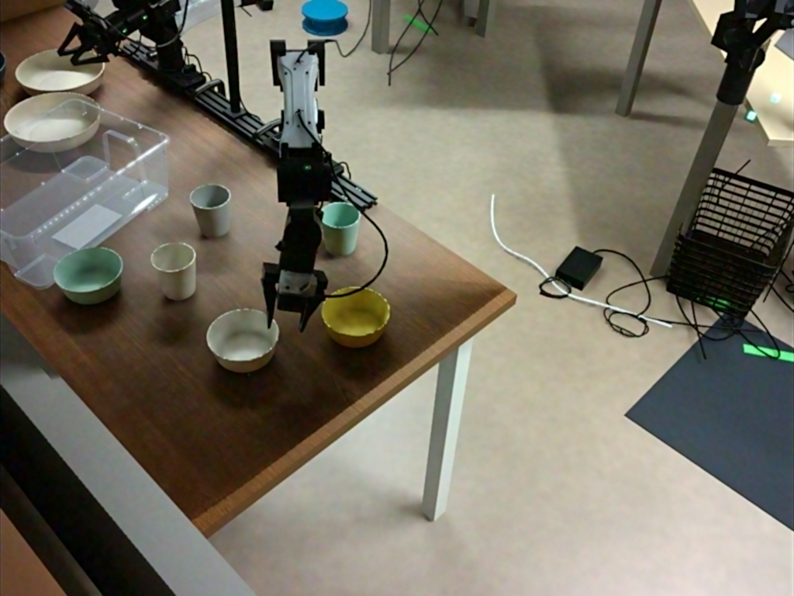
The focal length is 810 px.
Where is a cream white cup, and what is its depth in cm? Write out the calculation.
Pixel: (181, 265)
Endpoints: (173, 243), (173, 299)
Span in the image = 299 - 243 = 56 px
Actual span ≈ 10.1 cm
Distance = focal length · actual span / span in the image = 810 · 10.1 / 56 = 146.1 cm
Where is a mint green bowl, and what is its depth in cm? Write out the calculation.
Pixel: (78, 277)
Endpoints: (53, 275), (121, 275)
Span in the image = 121 - 53 = 68 px
Actual span ≈ 11.7 cm
Distance = focal length · actual span / span in the image = 810 · 11.7 / 68 = 139.4 cm
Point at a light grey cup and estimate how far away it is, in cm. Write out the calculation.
Pixel: (214, 212)
Endpoints: (210, 184), (210, 237)
Span in the image = 237 - 184 = 53 px
Actual span ≈ 10.3 cm
Distance = focal length · actual span / span in the image = 810 · 10.3 / 53 = 157.4 cm
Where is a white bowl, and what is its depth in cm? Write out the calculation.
Pixel: (229, 339)
Endpoints: (207, 340), (277, 340)
Span in the image = 277 - 207 = 70 px
Actual span ≈ 11.6 cm
Distance = focal length · actual span / span in the image = 810 · 11.6 / 70 = 134.2 cm
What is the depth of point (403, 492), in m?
2.06
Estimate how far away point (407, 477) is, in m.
2.09
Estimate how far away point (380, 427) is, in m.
2.20
